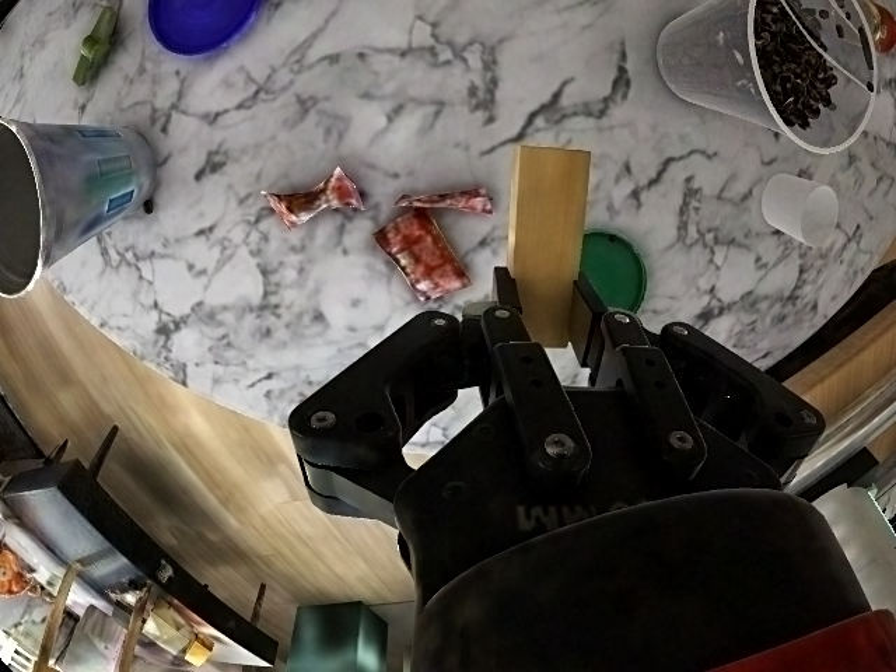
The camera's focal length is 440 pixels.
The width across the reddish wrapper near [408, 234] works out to 3.5 cm.
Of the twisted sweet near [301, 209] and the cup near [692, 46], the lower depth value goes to the cup.
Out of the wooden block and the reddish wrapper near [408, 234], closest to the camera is the wooden block.
